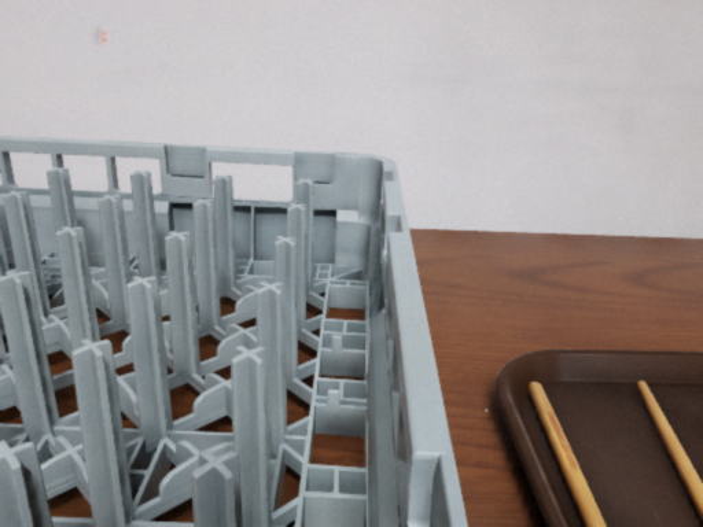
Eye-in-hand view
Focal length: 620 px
From the viewpoint, the grey dishwasher rack @ (275, 277) is farther than the wooden chopstick @ (592, 519) by approximately 5 centimetres.
From the viewpoint, the point at (133, 290) is farther than the point at (98, 354) by approximately 5 centimetres.
From the viewpoint, the point at (345, 162) is farther than the point at (32, 428) by approximately 17 centimetres.
From the viewpoint, the point at (24, 28) is farther than the point at (154, 401) by approximately 26 centimetres.
The picture puts the point at (368, 7) at a depth of 53 centimetres.
